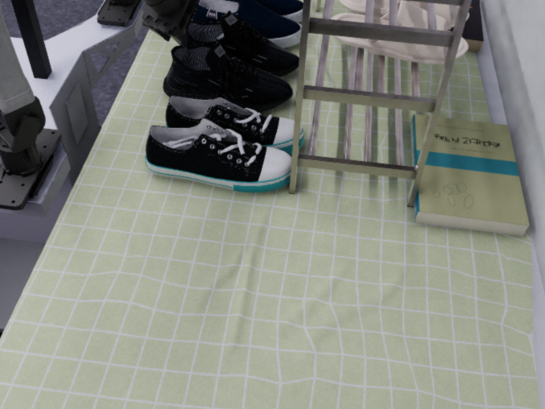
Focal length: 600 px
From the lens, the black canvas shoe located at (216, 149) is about 107 cm away.
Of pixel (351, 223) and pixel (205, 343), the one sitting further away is pixel (351, 223).
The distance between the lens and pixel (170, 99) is 112 cm.
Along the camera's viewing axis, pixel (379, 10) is 108 cm out.
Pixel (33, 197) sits 105 cm from the camera.
